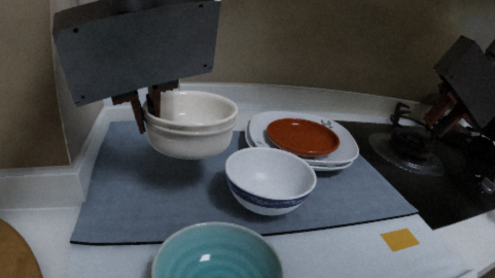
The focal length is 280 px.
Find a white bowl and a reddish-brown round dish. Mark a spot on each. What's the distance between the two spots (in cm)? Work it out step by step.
White bowl: pixel (250, 178), depth ≈ 40.9 cm
Reddish-brown round dish: pixel (286, 133), depth ≈ 54.0 cm
Gap across the image ≈ 11.3 cm
Depth gap = 54.0 − 40.9 = 13.1 cm
Distance = √(gap across the image² + depth gap²) = √(11.3² + 13.1²) = 17.3 cm
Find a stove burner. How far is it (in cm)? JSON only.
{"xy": [427, 145], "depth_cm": 56.2}
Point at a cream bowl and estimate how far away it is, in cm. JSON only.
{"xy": [208, 107], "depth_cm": 39.0}
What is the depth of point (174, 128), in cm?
29.4
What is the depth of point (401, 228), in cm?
37.7
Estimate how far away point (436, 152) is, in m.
0.640
